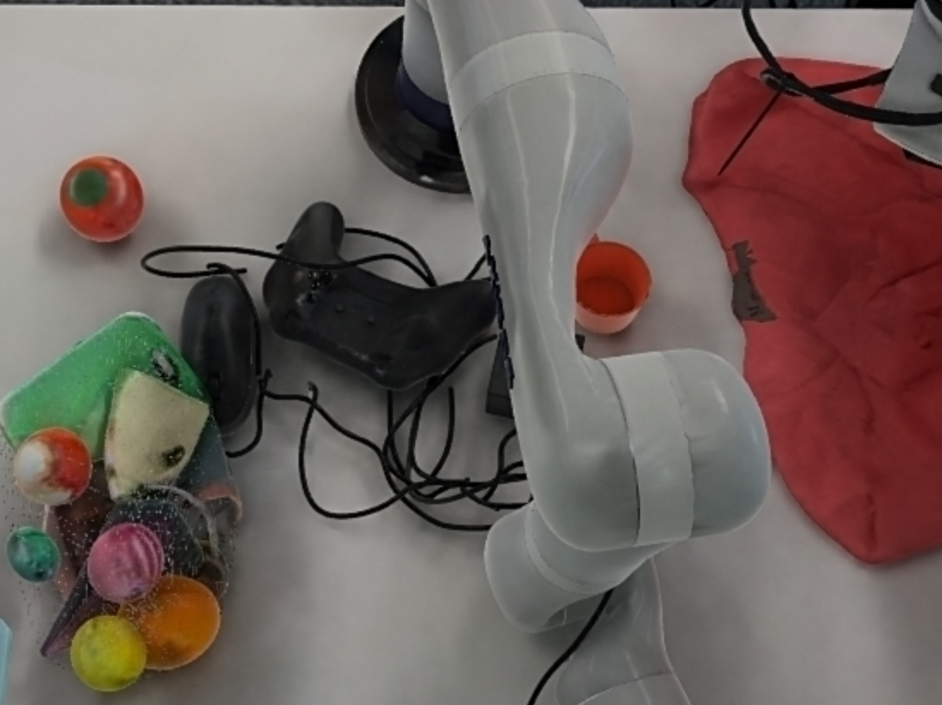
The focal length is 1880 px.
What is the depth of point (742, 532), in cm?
123.6
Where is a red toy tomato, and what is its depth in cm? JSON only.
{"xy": [108, 213], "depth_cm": 131.4}
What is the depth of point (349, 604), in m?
1.215
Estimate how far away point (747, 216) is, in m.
1.349
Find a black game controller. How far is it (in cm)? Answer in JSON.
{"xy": [311, 302], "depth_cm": 127.1}
